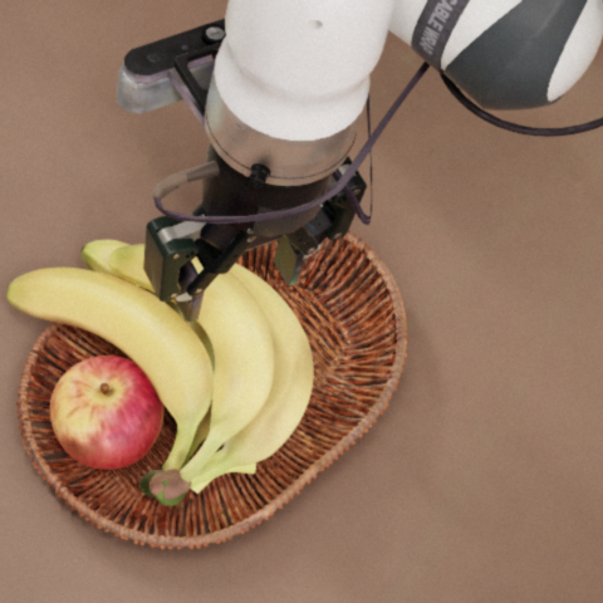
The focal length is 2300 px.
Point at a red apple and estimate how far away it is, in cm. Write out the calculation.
Position in the image: (123, 407)
Edges: (77, 363), (133, 463)
Span in the image = √((133 − 77)² + (463 − 363)²) = 115 px
Physical span ≈ 7.6 cm
Distance = focal length × physical span / span in the image = 2300 × 7.6 / 115 = 152.0 cm
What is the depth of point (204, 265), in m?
1.429
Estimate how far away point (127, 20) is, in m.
1.728
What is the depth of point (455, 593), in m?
1.532
